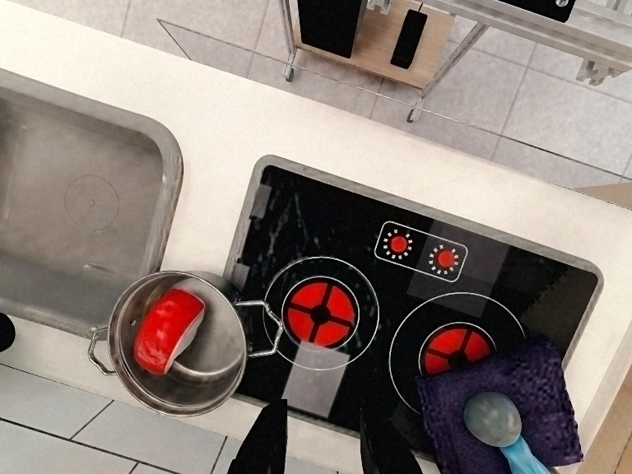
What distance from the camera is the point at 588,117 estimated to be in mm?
811

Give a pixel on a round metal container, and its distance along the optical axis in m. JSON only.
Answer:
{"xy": [226, 322], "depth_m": 0.180}

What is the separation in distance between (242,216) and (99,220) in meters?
0.189

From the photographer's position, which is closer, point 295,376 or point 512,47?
point 295,376

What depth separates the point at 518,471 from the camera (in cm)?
16.6

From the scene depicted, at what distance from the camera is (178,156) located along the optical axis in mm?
174

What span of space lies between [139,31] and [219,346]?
1.152 meters

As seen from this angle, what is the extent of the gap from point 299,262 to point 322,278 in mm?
21

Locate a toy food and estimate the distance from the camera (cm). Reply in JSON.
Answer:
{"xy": [160, 336], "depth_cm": 15.2}

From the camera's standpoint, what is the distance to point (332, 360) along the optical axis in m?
0.185

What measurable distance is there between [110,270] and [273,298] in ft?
0.652

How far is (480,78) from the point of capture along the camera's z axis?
0.806 metres

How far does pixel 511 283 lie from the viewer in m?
0.178

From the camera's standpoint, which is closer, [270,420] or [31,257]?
[270,420]

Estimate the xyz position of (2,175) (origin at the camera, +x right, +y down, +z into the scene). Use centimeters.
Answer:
(-32.5, -6.4, 24.2)

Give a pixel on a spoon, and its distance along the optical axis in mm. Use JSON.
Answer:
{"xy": [491, 420], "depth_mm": 160}

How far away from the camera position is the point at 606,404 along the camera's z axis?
189mm

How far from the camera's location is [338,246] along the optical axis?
17.7cm

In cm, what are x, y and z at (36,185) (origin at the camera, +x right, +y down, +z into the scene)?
(-29.5, -5.4, 24.6)
